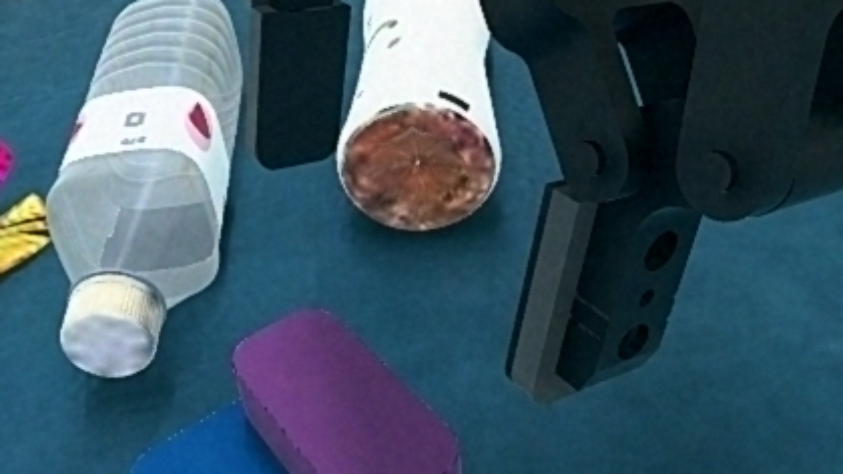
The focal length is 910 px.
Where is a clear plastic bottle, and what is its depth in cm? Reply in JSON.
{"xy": [173, 137], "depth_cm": 34.7}
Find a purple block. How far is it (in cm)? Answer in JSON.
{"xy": [326, 416], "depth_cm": 20.1}
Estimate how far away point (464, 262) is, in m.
0.352
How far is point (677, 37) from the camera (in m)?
0.127
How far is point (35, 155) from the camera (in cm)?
47.2
